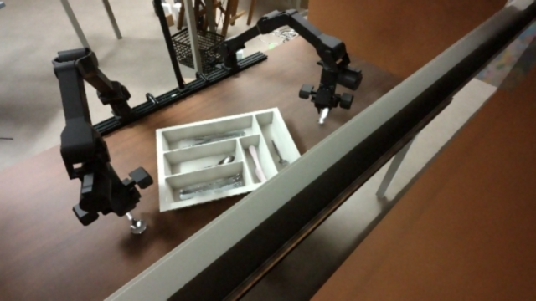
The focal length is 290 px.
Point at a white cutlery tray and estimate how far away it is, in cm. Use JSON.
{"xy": [272, 120], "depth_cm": 106.9}
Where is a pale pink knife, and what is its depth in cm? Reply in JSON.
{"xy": [260, 174], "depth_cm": 90.5}
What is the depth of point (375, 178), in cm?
183.2
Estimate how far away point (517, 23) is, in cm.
78.4
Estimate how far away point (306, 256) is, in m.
1.489
